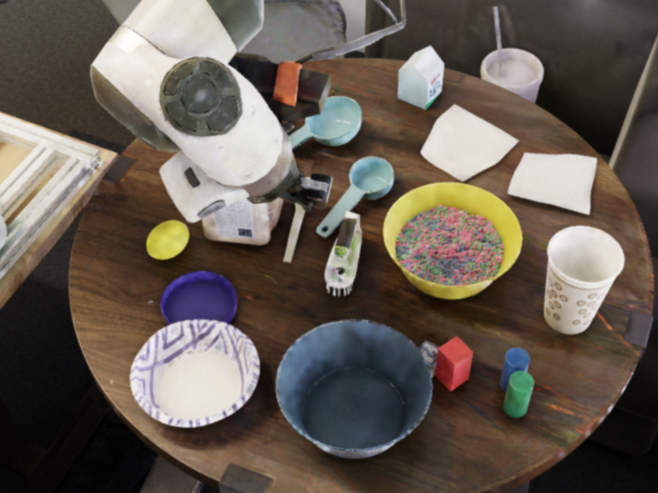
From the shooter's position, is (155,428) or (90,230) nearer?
(155,428)

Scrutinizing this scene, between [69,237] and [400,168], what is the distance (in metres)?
1.575

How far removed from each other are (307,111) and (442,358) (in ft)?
1.121

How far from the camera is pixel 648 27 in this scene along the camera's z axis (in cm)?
218.2

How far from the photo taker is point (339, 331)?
1.172 m

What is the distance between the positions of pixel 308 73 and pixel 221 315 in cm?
37.0

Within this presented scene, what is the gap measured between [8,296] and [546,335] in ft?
2.880

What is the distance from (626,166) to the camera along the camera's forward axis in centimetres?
185.4

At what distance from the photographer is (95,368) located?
120.7 cm

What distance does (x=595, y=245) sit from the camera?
1194mm

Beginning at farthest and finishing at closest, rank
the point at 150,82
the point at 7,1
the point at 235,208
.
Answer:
the point at 235,208 → the point at 7,1 → the point at 150,82

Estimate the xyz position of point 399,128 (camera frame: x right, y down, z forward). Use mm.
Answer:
(105, -176, 1473)

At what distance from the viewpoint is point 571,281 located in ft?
3.725

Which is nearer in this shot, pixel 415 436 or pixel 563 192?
pixel 415 436

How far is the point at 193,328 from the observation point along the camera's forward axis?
120.8 cm

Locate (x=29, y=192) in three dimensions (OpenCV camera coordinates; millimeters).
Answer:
(-511, -92, 1722)

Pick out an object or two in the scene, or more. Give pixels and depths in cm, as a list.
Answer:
- milk carton (422, 73): 145.2 cm
- lemon (159, 239): 128.3 cm
- green cylinder block (512, 400): 113.0 cm
- small teal measuring cup (372, 170): 139.7 cm
- large blue-grey bowl (342, 390): 118.0 cm

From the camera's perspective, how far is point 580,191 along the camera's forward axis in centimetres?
137.8
